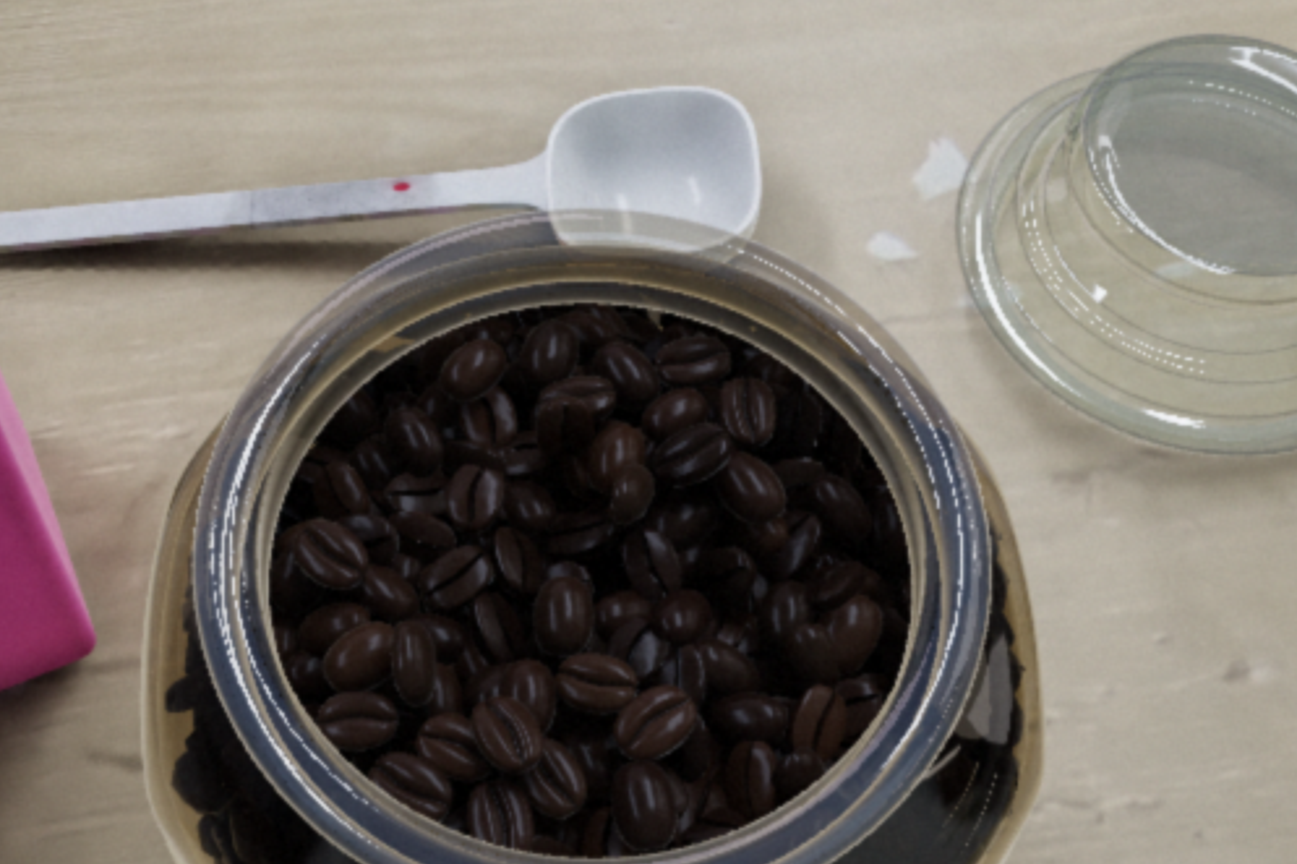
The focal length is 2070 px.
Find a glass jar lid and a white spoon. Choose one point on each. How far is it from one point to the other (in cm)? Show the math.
Glass jar lid: at (1253, 199), depth ≈ 38.7 cm
White spoon: at (705, 129), depth ≈ 43.9 cm
Difference across the image ≈ 9.9 cm
Depth difference = 43.9 - 38.7 = 5.2 cm
Total distance = sqrt(difference across the image^2 + depth difference^2) = sqrt(9.9^2 + 5.2^2) = 11.2 cm
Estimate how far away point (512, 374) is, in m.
0.28
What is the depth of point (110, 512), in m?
0.41
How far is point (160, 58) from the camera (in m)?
0.47
